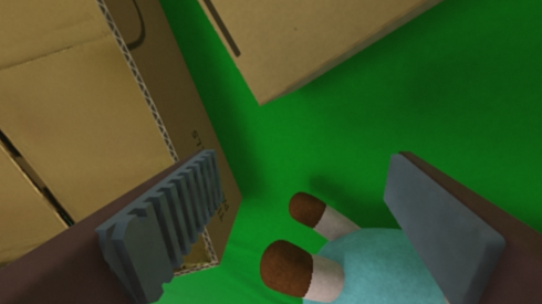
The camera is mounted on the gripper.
point (40, 98) less than 100 millimetres from the end effector fingertips
True or false?
false
what sideways move puts the gripper in line with point (33, 182)? (Unit: mm)
250 millimetres to the left
From the end effector's own viewpoint, up or down to point at point (33, 182)?
down
how far ahead along the gripper direction is point (33, 182)
(Unit: mm)
~101 millimetres
